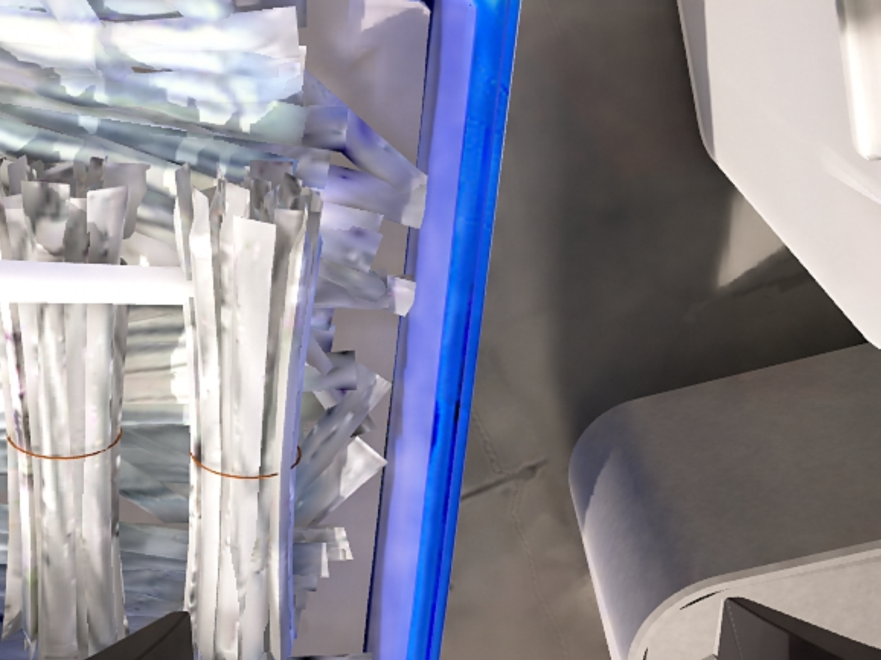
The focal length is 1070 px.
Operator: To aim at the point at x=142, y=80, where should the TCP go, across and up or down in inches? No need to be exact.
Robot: Left 5 inches / up 2 inches
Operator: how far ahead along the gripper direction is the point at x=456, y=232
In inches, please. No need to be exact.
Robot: 11 inches
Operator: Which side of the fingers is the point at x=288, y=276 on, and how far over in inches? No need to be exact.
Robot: Left 2 inches
